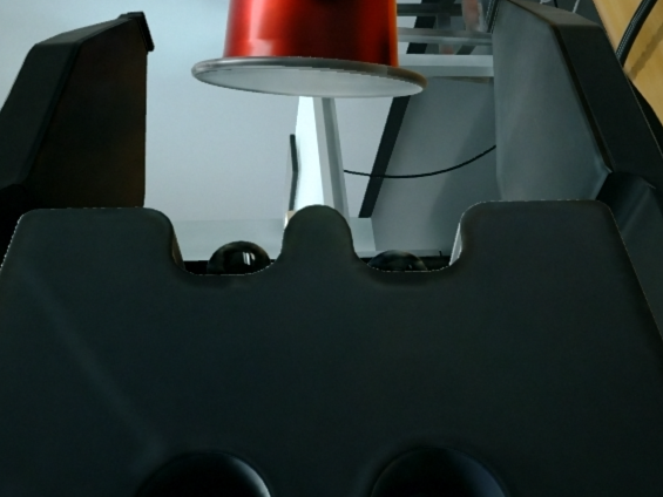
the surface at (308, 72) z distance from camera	87 millimeters
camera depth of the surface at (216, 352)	33 millimeters
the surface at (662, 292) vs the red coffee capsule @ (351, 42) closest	the surface at (662, 292)
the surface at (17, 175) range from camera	65 millimeters
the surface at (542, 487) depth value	29 millimeters
